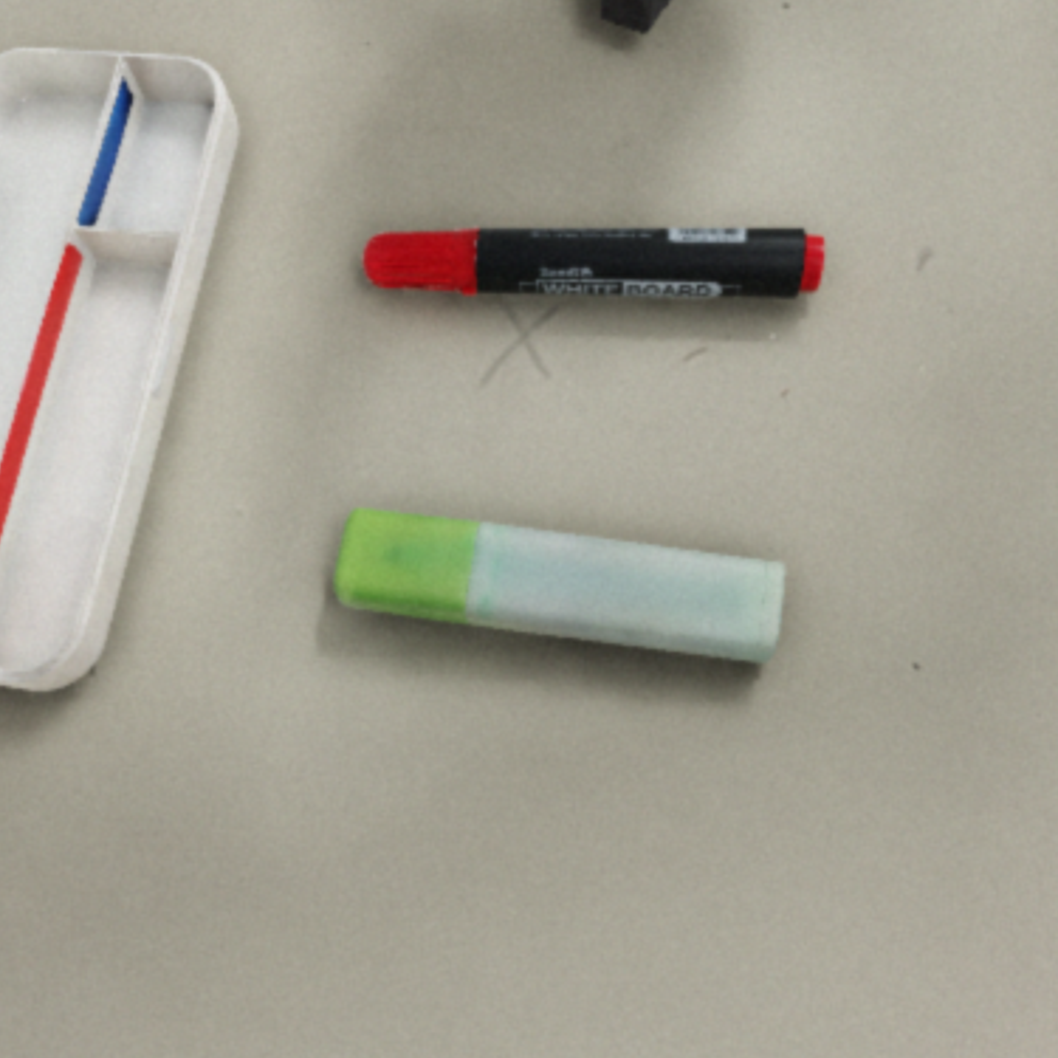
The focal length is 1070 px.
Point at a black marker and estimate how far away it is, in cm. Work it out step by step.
Position in the image: (774, 252)
Endpoints: (477, 263), (823, 263)
Size in the image = 823 - 477 = 346 px
True size ≈ 9.3 cm
Distance from the camera = focal length × true size / size in the image = 1070 × 9.3 / 346 = 28.8 cm
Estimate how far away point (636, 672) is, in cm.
28.4
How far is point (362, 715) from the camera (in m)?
0.292
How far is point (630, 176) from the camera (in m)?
0.320
